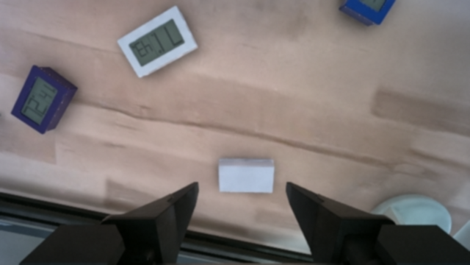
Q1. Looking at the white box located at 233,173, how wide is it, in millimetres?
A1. About 34 mm

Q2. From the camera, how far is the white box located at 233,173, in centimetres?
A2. About 19.3 cm

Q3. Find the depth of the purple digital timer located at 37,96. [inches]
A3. About 6.9 in

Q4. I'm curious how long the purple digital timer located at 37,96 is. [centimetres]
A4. About 5.9 cm

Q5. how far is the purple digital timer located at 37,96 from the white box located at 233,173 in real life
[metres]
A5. About 0.195 m

